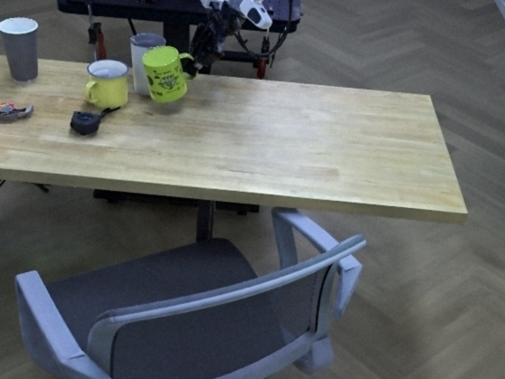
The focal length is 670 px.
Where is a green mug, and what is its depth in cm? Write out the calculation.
Location: (168, 69)
Opposite edges: (165, 46), (178, 98)
Size in pixels = sqrt((178 - 165)^2 + (98 - 46)^2) = 54 px
Real size ≈ 12.0 cm
Depth = focal length * real size / size in pixels = 670 * 12.0 / 54 = 148.9 cm
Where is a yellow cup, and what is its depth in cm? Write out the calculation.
Location: (100, 82)
Opposite edges: (87, 83), (127, 85)
Size in pixels = sqrt((127 - 87)^2 + (85 - 83)^2) = 40 px
Real size ≈ 9.6 cm
Depth = focal length * real size / size in pixels = 670 * 9.6 / 40 = 160.8 cm
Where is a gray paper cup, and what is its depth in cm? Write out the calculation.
Location: (20, 68)
Opposite edges: (18, 18), (18, 82)
Size in pixels = 82 - 18 = 64 px
Real size ≈ 15.4 cm
Depth = focal length * real size / size in pixels = 670 * 15.4 / 64 = 161.2 cm
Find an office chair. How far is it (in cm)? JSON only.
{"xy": [192, 313], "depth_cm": 105.9}
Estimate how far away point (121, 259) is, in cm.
220.8
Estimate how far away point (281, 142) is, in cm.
152.7
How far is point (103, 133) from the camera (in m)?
1.512
